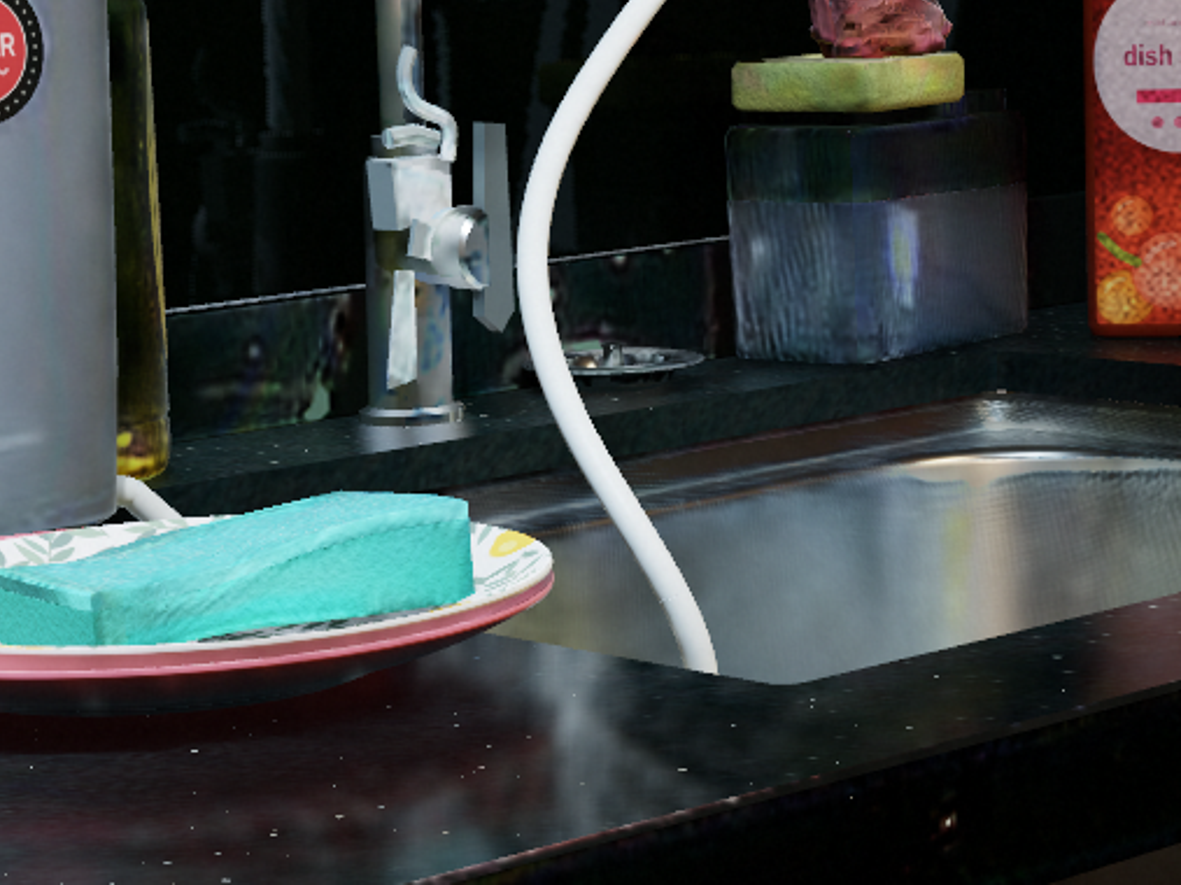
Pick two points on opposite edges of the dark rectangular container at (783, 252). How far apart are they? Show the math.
Physical size ≈ 7.1 cm
Edge pixels: (876, 200), (886, 360)
Apparent size = √((886 - 876)² + (360 - 200)²) = 160 px
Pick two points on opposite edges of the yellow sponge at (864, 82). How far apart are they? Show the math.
Physical size ≈ 10.4 cm
Edge pixels: (732, 82), (964, 82)
Apparent size = 964 - 732 = 232 px
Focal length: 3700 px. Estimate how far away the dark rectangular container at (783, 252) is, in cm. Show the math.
Depth = focal length × physical size / apparent size = 3700 × 7.1 / 160 = 164.2 cm
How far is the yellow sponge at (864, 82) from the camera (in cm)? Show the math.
Depth = focal length × physical size / apparent size = 3700 × 10.4 / 232 = 165.9 cm
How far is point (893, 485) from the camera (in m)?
1.570
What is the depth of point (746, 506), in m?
1.514
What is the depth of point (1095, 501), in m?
1.580
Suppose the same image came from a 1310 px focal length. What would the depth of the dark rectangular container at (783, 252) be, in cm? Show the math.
Depth = focal length × physical size / apparent size = 1310 × 7.1 / 160 = 58.1 cm
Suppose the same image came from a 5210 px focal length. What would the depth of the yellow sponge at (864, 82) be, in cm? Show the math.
Depth = focal length × physical size / apparent size = 5210 × 10.4 / 232 = 233.6 cm
